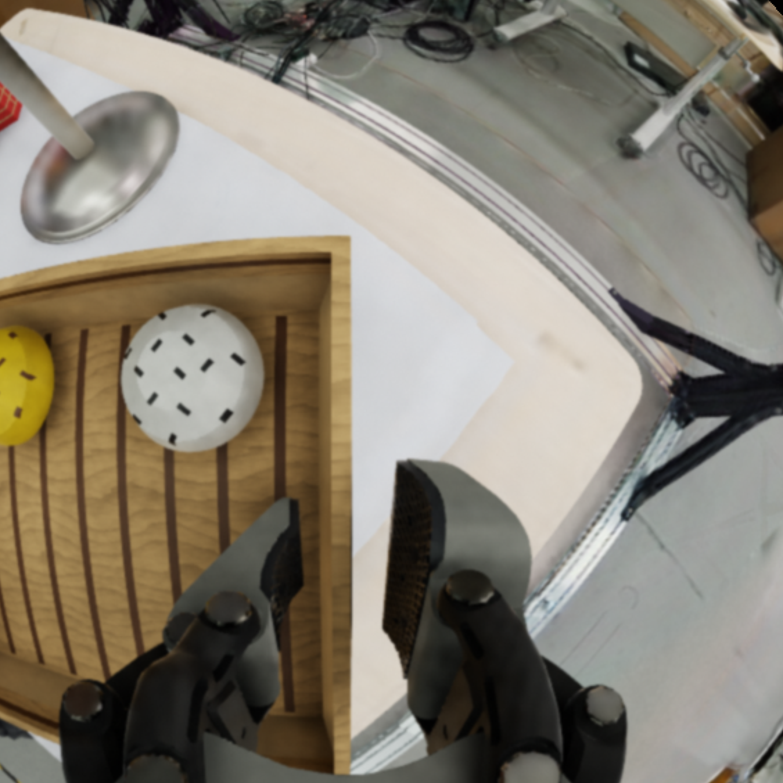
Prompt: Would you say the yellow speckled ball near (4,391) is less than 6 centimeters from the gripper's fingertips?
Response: no

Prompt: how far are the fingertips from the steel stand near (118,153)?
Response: It's 11.3 inches.

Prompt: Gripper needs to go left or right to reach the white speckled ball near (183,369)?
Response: I'm going with left.

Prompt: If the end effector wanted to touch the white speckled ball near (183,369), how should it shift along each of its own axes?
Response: Using the gripper's own axes, the move from the fingertips to the white speckled ball near (183,369) is 1.8 inches to the left, 1.5 inches up and 0.4 inches forward.

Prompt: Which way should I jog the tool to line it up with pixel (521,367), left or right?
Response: Right, as far as I can tell.

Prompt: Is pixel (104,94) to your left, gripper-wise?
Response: yes

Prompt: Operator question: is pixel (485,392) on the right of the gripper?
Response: yes

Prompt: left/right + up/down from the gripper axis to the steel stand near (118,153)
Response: Move the gripper 6.3 inches to the left and 5.8 inches up.

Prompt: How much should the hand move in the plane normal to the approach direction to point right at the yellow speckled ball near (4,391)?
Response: The sideways and vertical offset from the gripper's axis to the yellow speckled ball near (4,391) is 4.7 inches to the left and 1.4 inches up.

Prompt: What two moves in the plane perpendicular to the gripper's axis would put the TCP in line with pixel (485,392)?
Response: In the gripper frame, pointing the fingers straight at pixel (485,392) calls for a shift of 3.3 inches to the right and 0.6 inches down.

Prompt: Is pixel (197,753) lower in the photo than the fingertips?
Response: Yes.

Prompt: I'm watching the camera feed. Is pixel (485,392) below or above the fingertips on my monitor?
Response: Pixel (485,392) appears above the fingertips in the picture.

